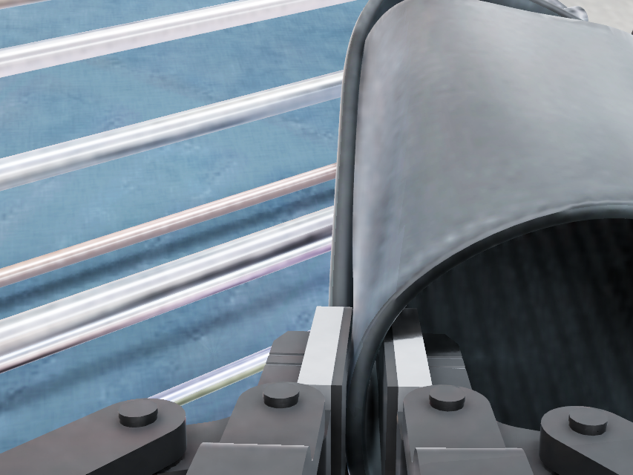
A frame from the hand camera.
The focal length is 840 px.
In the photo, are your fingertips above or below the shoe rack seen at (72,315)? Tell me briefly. In the photo, the fingertips are below the shoe rack seen at (72,315).
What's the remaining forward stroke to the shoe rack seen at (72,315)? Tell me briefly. 8.4 cm in the pointing direction.
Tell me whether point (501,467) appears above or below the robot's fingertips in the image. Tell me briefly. In the image, point (501,467) is below the robot's fingertips.
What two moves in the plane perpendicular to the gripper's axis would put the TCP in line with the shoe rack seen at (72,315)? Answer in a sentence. The gripper should go 8.5 cm left and 2.1 cm down.
